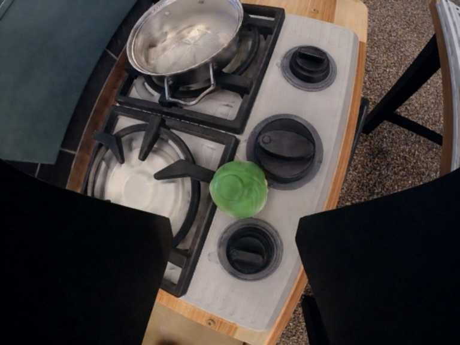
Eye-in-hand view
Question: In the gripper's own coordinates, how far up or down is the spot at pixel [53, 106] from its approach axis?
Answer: up by 0.040 m

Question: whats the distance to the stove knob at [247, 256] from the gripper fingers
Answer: 0.066 m

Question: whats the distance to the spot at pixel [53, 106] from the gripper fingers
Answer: 0.189 m

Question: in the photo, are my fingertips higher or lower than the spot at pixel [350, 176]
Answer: lower

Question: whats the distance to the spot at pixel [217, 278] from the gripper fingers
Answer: 0.101 m

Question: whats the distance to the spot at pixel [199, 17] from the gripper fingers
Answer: 0.195 m

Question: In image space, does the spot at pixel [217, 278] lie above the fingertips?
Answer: no

